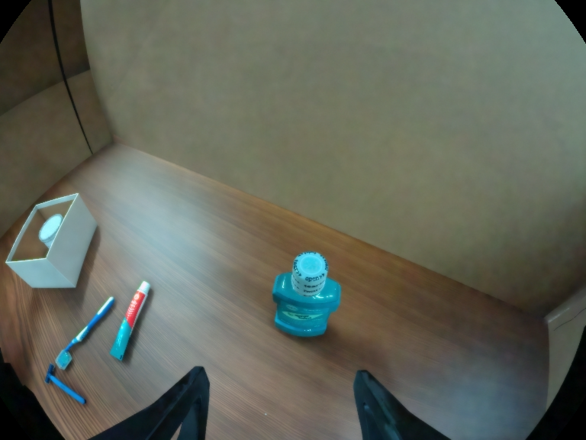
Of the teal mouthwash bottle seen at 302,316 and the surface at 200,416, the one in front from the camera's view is the surface at 200,416.
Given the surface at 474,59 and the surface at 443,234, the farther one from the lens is the surface at 443,234.
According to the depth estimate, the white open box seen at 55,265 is 276 millimeters from the camera.
